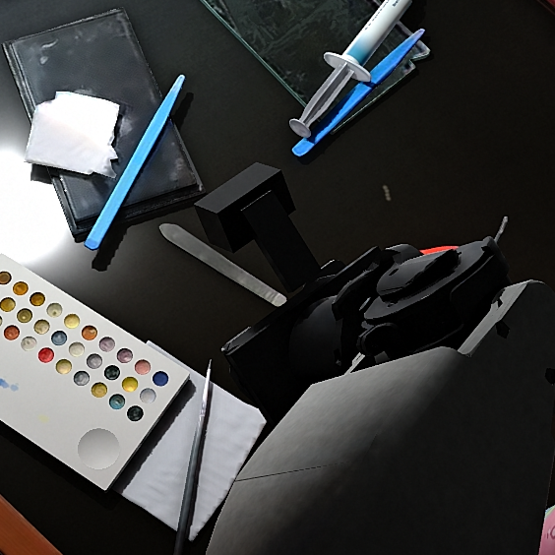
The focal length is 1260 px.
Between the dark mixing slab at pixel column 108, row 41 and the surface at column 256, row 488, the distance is forty-nine centimetres.
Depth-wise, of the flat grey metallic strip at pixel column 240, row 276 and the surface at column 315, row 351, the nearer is the surface at column 315, row 351.
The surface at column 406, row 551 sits forty-three centimetres from the camera.
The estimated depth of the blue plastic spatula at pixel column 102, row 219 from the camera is eighty-four centimetres.
